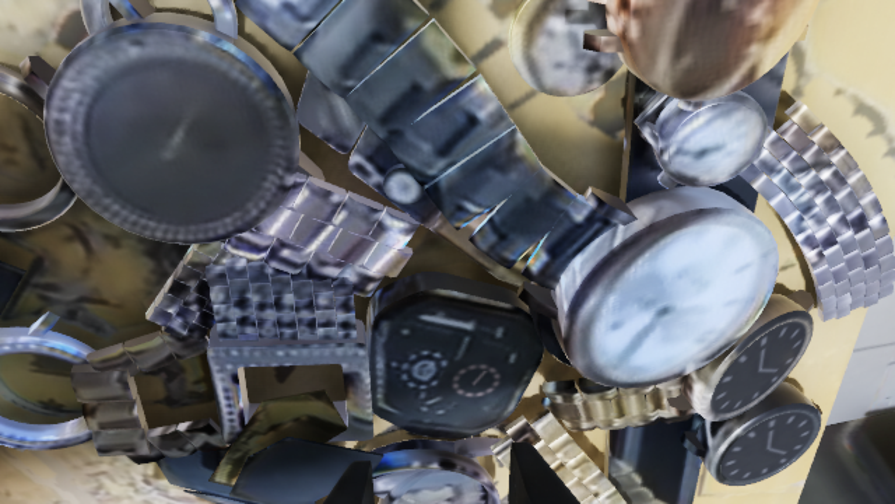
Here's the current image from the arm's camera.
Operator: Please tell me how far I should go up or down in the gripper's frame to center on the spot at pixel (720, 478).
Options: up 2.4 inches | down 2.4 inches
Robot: down 2.4 inches
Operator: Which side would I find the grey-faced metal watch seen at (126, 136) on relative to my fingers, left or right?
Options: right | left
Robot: left
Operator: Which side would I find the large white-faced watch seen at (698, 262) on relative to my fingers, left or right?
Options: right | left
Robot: right
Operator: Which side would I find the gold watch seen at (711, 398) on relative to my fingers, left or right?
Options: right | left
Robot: right
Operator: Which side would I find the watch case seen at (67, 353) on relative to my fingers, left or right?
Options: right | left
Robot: left
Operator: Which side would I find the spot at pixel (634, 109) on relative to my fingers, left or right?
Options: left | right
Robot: right
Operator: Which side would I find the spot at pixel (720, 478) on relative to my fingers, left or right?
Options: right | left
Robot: right
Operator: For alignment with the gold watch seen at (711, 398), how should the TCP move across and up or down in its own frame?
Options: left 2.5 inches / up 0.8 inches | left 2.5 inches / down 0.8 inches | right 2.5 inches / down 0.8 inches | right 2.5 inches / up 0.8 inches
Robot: right 2.5 inches / down 0.8 inches
